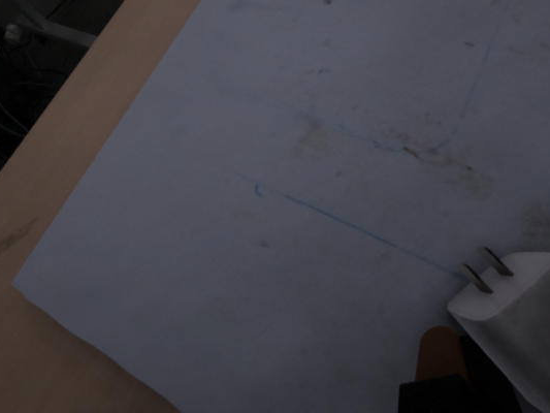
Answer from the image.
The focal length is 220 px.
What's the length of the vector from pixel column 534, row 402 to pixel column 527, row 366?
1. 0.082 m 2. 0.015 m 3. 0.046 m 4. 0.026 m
4. 0.026 m
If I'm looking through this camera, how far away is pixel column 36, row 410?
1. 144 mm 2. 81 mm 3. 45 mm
1. 144 mm
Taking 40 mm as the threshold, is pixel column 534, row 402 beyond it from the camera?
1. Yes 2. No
1. Yes
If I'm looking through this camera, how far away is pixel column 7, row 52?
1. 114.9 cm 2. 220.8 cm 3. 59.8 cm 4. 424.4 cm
1. 114.9 cm
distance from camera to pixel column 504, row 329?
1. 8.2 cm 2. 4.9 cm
1. 8.2 cm
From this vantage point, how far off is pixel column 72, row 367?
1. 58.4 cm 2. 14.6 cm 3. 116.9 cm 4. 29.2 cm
2. 14.6 cm
